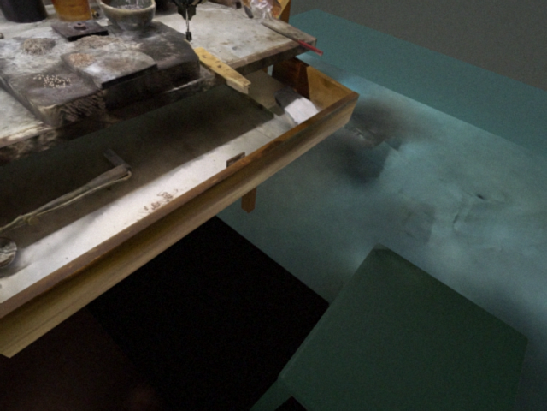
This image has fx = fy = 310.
How far away does the red handled file located at (302, 43) sit from the point where this was shot? 699 millimetres
how far between the surface at (149, 141) and the red handled file located at (302, 43) 404 millimetres
What is the distance between the surface at (182, 35) and the flat grey slab located at (110, 65), measured point to point? 189 millimetres
What is the depth value of the ceramic bowl located at (142, 19)? 549 millimetres
